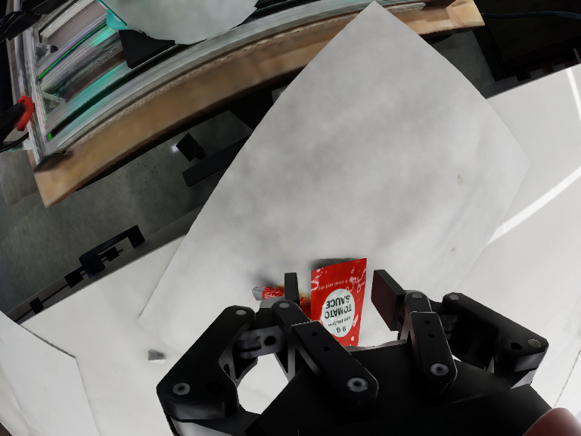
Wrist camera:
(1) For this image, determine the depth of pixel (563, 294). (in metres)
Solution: 0.194
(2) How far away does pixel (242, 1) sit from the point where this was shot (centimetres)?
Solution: 17.4
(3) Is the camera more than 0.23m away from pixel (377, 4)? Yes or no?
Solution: no
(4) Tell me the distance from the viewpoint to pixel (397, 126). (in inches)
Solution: 6.1
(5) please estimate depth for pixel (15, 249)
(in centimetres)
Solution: 104.5
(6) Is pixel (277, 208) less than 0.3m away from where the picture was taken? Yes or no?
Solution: yes
